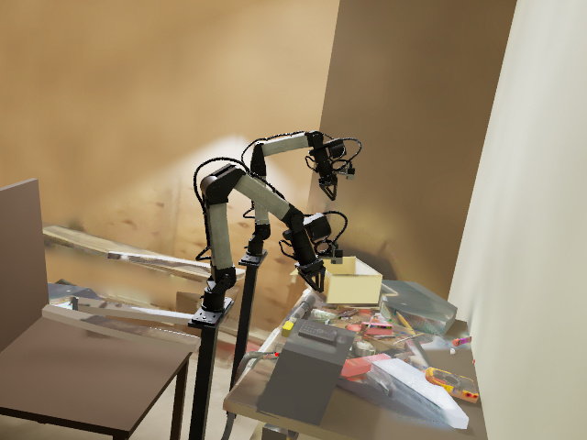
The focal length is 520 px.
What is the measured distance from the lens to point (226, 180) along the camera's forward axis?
4.614 feet

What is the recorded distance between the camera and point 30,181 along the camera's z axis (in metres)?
1.898

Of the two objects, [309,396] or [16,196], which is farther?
[16,196]

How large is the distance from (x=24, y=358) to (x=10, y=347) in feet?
0.305

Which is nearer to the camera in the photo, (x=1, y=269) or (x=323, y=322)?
(x=323, y=322)

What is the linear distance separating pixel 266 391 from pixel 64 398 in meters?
0.752

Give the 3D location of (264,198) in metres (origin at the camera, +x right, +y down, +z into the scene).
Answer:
(-0.083, -0.062, 1.479)

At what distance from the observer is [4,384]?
61.00 inches

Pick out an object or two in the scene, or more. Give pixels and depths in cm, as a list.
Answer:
- large dark grey box (297, 361): 113.2 cm
- yellow multimeter (462, 390): 128.3 cm

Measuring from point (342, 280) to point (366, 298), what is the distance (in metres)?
0.124

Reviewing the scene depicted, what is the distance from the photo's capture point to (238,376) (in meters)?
1.347

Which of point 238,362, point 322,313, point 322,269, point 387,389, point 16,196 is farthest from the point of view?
point 238,362

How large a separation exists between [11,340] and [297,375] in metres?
1.180

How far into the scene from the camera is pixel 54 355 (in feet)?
5.729

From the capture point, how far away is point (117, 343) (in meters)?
1.886

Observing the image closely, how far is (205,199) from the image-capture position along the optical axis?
1.414 metres

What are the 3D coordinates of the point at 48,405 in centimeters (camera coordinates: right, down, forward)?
(-70.5, 53.3, 148.5)

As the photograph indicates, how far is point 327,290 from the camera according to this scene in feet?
5.778
